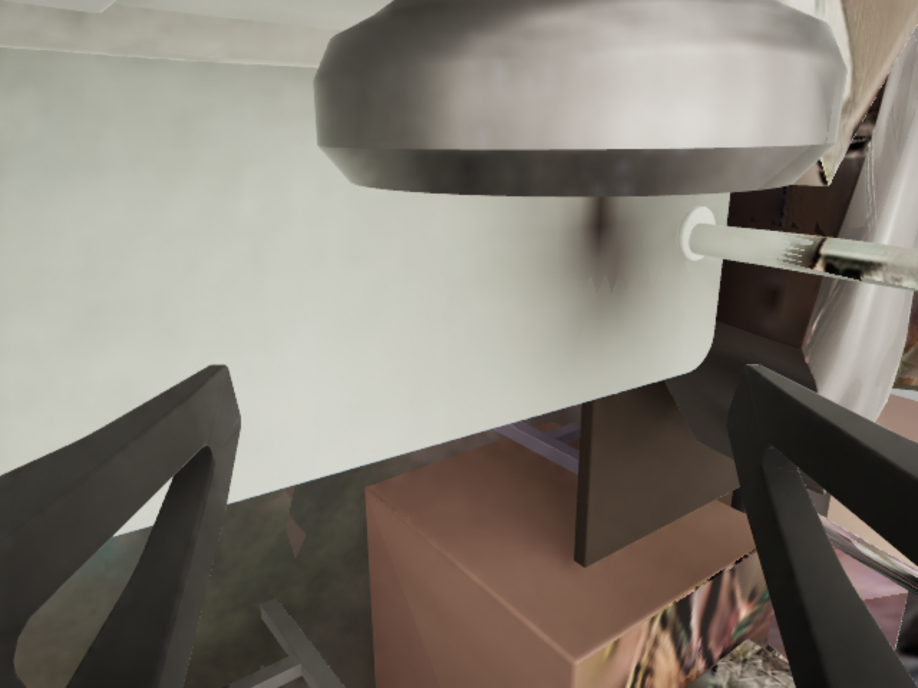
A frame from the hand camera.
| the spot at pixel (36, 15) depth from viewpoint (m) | 0.211 |
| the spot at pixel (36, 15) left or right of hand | left |
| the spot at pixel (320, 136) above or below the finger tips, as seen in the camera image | above |
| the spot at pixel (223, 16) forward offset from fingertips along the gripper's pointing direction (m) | 0.156 |
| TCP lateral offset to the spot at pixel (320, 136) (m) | 0.026 to the left |
